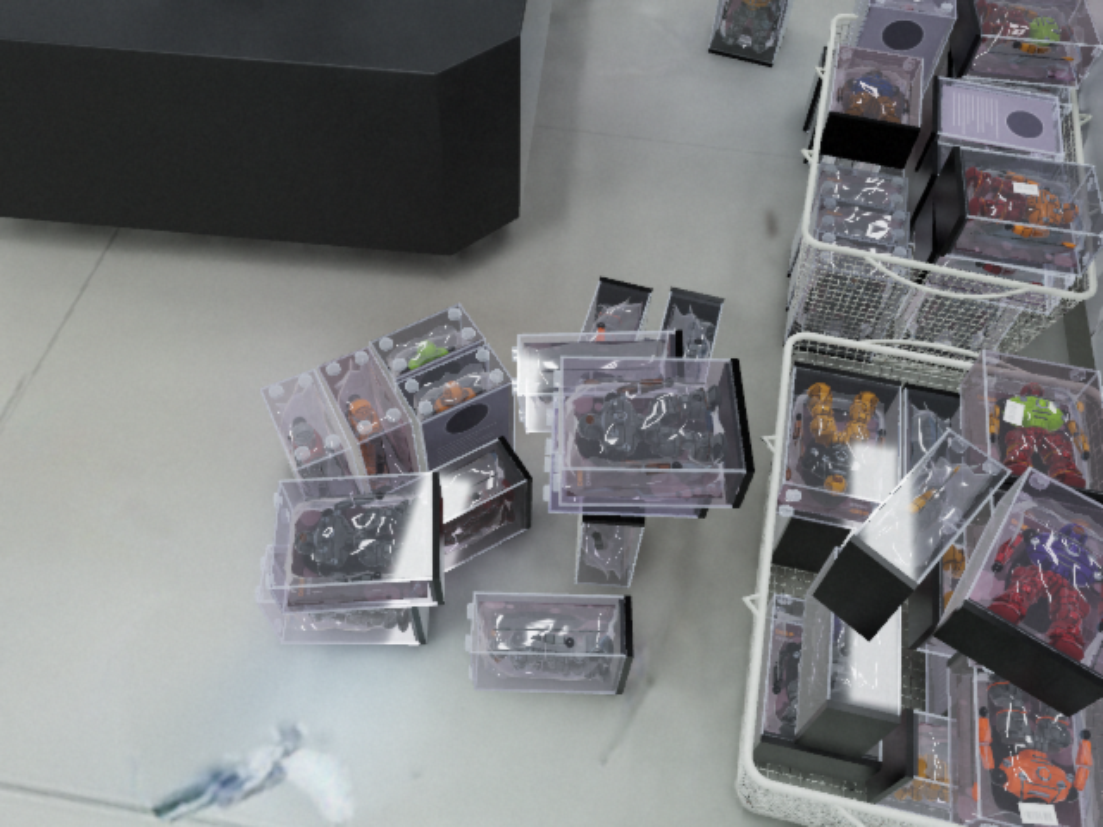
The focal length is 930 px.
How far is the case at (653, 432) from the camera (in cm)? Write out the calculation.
Actual span ~ 11.7 cm
Edge pixels: (558, 432), (749, 432)
Span in the image = 749 - 558 = 191 px
Distance = focal length * actual span / span in the image = 930 * 11.7 / 191 = 57.0 cm
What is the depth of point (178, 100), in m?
0.792
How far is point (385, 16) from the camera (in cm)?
79.0
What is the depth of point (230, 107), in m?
0.793
